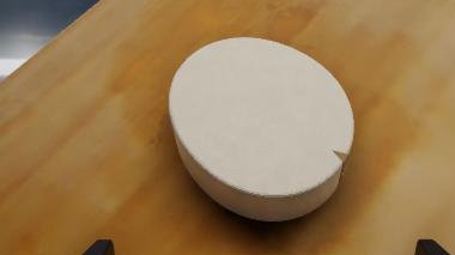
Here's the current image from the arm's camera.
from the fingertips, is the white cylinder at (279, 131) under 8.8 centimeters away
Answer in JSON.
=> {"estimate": true}
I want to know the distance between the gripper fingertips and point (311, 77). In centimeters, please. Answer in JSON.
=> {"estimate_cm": 6.3}
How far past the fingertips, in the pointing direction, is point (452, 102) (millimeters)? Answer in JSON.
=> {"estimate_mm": 65}
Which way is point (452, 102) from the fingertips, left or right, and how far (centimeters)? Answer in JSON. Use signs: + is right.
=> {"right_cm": 7.4}
